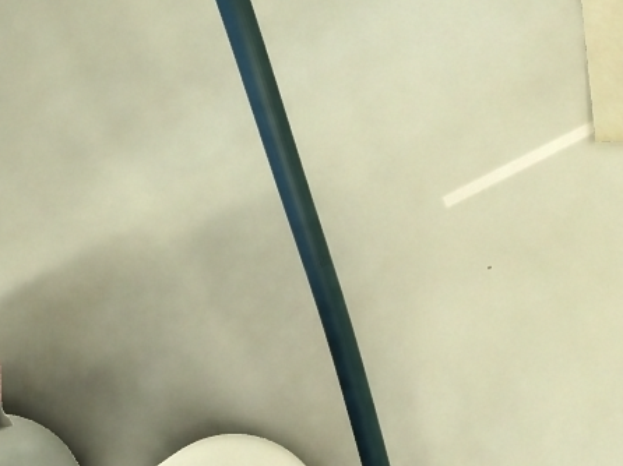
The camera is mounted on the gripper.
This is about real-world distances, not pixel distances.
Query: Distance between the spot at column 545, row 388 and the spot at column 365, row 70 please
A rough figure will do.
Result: It comes to 15 cm.
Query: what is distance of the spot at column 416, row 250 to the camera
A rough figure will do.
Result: The depth is 26 cm.
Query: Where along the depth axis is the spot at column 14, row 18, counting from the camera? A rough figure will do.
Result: Roughly 27 cm from the viewpoint.
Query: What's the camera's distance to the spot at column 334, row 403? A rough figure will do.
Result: I'd say 25 cm.
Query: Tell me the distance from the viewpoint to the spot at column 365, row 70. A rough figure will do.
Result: The camera is 27 cm from the spot at column 365, row 70.
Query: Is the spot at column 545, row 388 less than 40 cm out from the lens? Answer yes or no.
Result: Yes
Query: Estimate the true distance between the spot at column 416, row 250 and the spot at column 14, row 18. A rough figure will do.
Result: Roughly 20 cm in a straight line.
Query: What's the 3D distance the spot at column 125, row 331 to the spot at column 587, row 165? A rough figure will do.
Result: Roughly 20 cm in a straight line.
